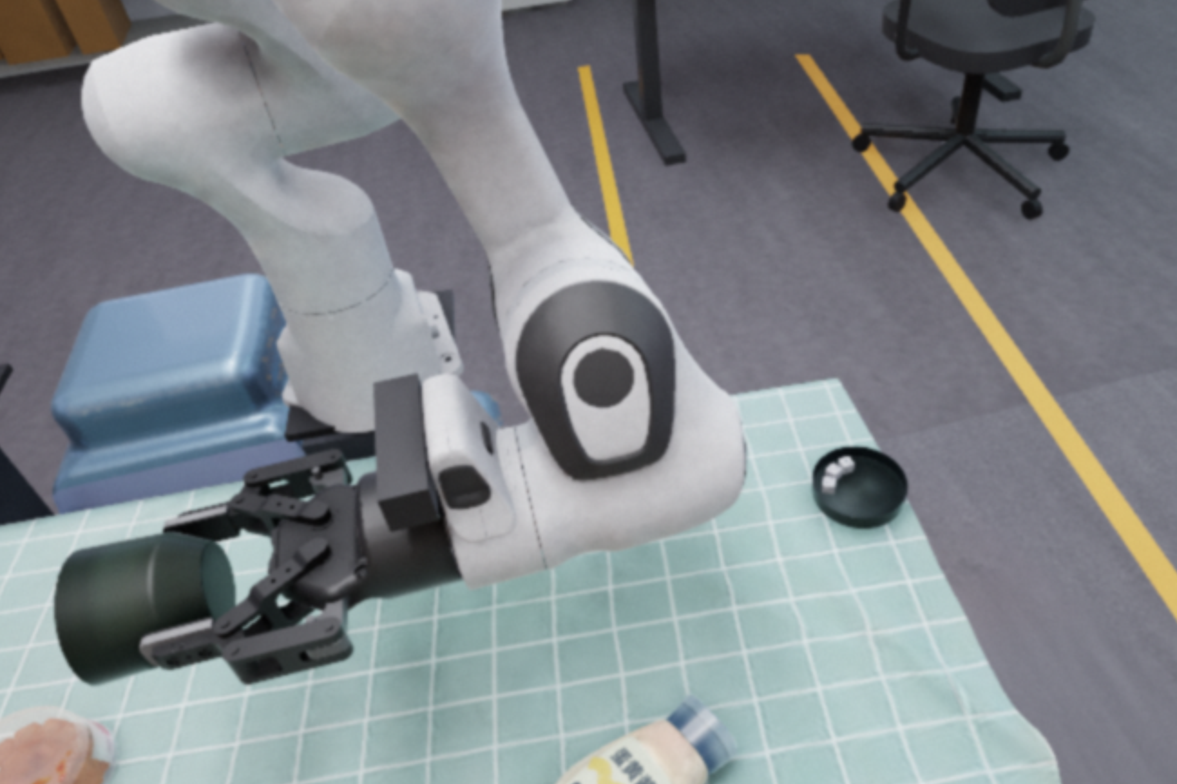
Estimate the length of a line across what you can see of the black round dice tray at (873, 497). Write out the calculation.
Real size ≈ 8.5 cm
Edge pixels: (811, 487), (907, 487)
Size in the image = 907 − 811 = 96 px
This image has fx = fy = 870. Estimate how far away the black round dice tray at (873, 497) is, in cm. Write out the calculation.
Depth = focal length × real size / size in the image = 870 × 8.5 / 96 = 77.0 cm
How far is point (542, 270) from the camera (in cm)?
49.8
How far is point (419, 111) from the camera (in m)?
0.483
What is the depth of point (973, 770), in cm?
59.4
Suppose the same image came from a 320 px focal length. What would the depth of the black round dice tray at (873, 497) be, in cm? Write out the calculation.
Depth = focal length × real size / size in the image = 320 × 8.5 / 96 = 28.3 cm
